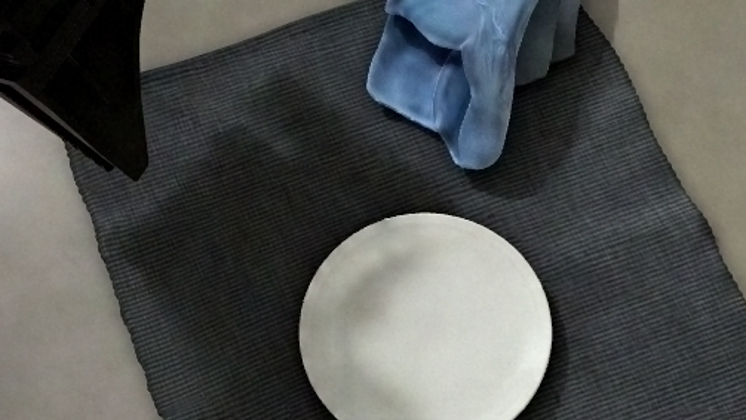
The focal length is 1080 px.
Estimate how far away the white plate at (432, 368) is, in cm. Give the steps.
Actual span ~ 14.0 cm
Edge pixels: (299, 333), (551, 333)
Span in the image = 551 - 299 = 252 px
Distance = focal length * actual span / span in the image = 1080 * 14.0 / 252 = 60.0 cm
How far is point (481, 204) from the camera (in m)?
0.641
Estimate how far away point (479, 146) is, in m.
0.622
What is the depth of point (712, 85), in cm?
67.8
